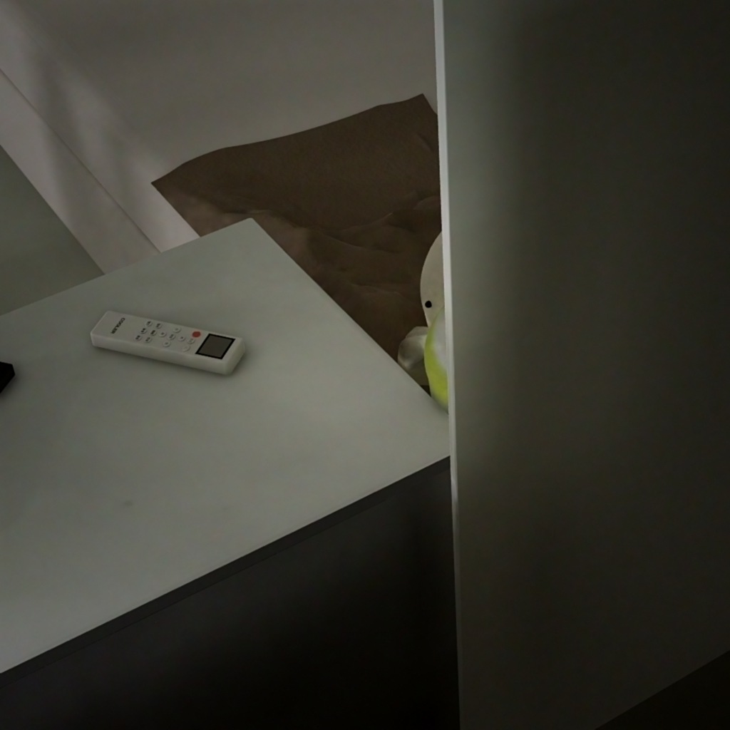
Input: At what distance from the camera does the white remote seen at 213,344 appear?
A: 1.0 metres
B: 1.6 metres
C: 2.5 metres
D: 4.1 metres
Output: B
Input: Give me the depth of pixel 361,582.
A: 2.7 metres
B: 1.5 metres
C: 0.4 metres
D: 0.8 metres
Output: B
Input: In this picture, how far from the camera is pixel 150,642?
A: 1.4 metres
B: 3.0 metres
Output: A
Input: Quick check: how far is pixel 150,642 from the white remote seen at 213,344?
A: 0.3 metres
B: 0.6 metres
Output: A
